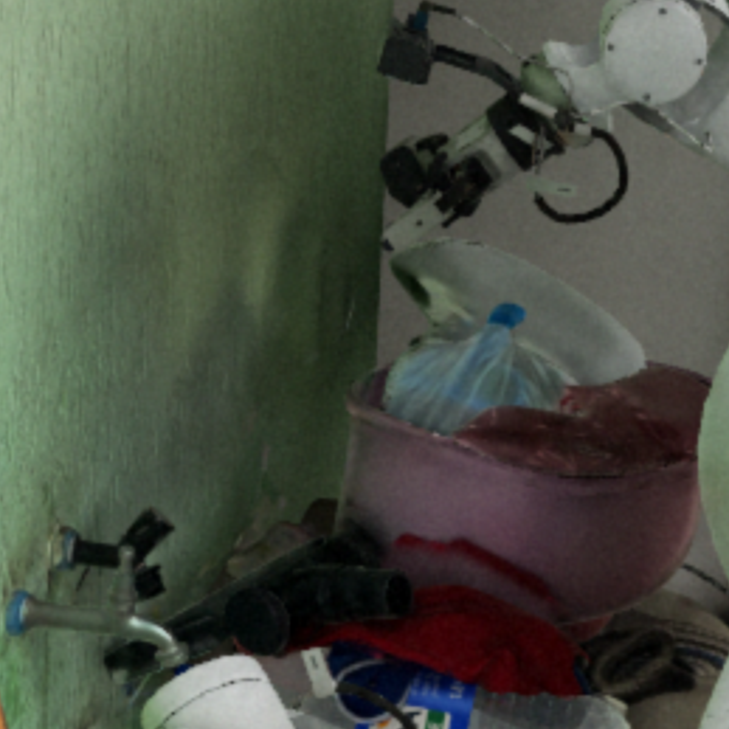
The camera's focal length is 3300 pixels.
### What is the depth value of the point at [372, 598]? Round it. Tell me briefly.
Looks like 2.4 m.

### How far into the scene is the red cloth at [533, 657], counting from the camera? Round it. Tell me briefly.
About 2.4 m from the camera.

### Distance, the point at [569, 80] to the red cloth at [533, 657]? Round it. Tell me briefly.
Around 0.4 m.

### What depth does the camera see the grey metal wall tap at [119, 615] at? Round it. Tell me briefly.
I'd estimate 2.2 m.

### Estimate depth: the pink container at [651, 437]. Round it. Tell me briefly.
Estimated at 2.5 m.

### How far is the pink container at [651, 437] from the grey metal wall tap at [119, 615]? Round it. Tell me briefly.
approx 0.5 m

